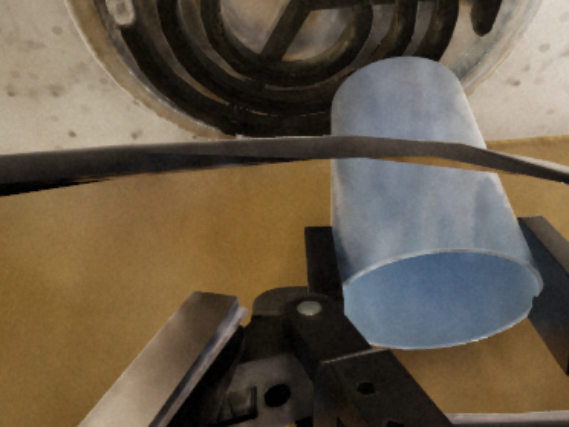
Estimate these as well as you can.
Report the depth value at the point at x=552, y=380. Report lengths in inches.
7.5 in

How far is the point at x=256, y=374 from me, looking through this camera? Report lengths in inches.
4.7 in

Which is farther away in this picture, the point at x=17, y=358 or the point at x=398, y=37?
the point at x=17, y=358

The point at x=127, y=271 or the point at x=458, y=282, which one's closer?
the point at x=458, y=282

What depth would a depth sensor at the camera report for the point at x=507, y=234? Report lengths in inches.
5.6 in

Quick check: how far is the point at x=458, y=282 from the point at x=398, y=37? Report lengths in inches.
2.7 in

